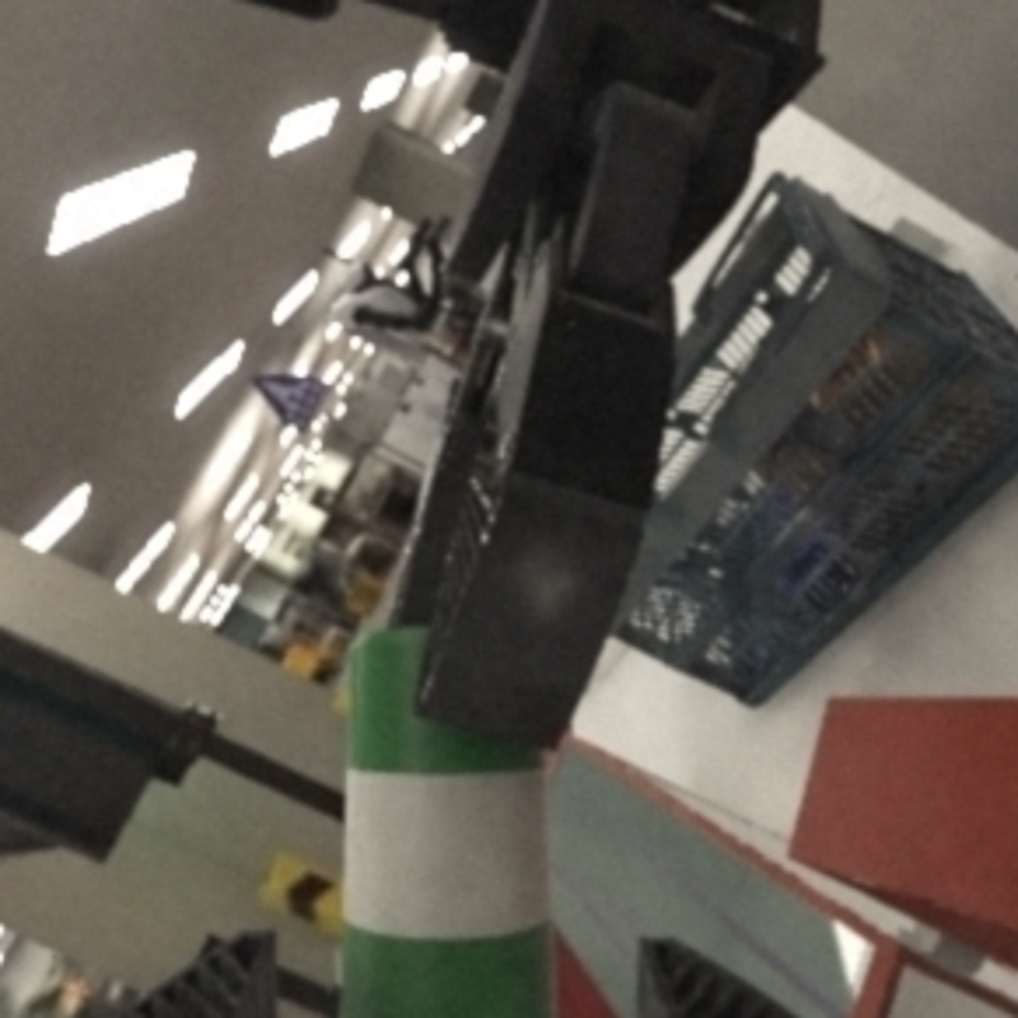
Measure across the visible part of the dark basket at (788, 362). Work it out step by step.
True size ≈ 33.9 cm
Edge pixels: (699, 681), (941, 262)
Size in pixels = sqrt((941 - 699)^2 + (681 - 262)^2) = 484 px
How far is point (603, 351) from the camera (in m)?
0.151
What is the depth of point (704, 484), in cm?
52.9
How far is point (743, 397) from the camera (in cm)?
49.5
